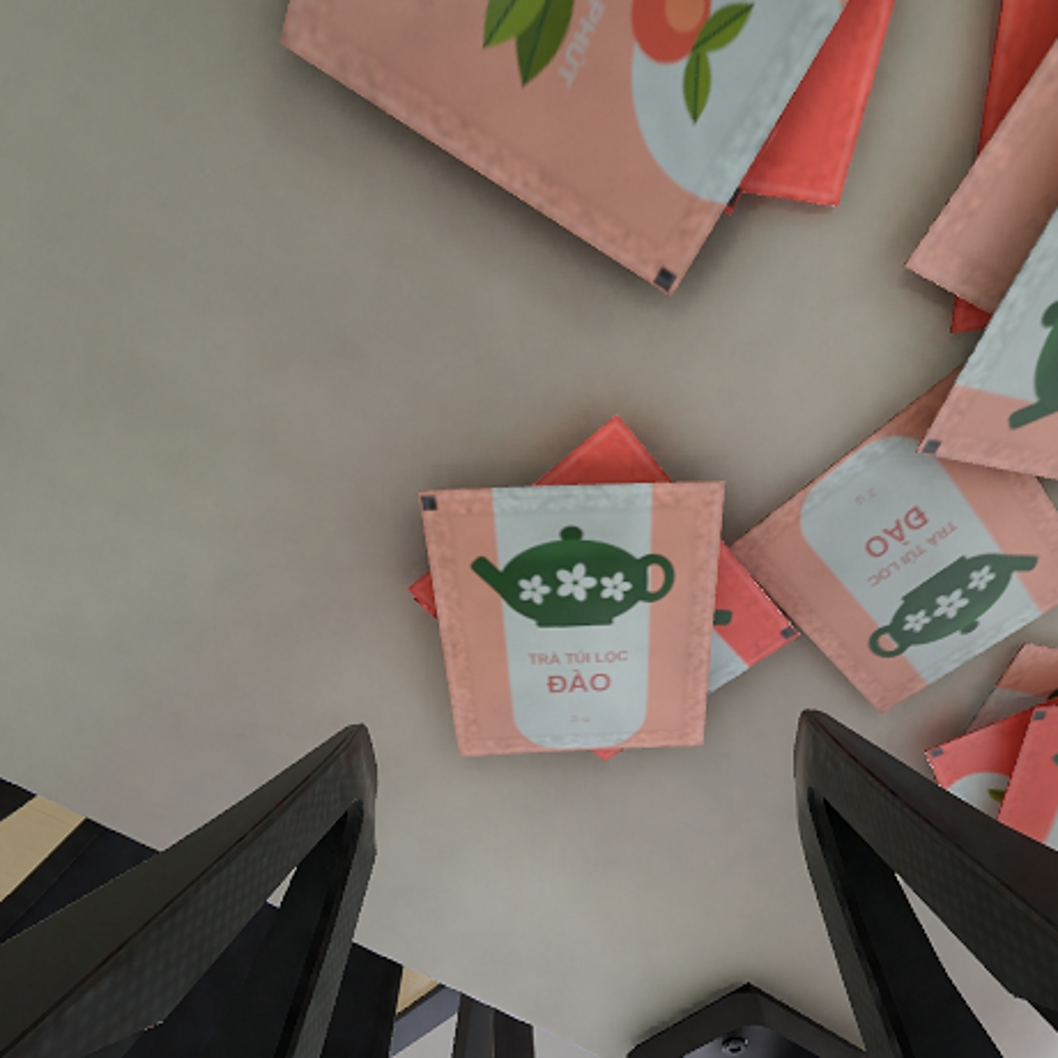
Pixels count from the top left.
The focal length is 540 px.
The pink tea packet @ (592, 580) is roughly 6 centimeters across.
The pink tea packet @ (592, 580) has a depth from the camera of 12 centimeters.
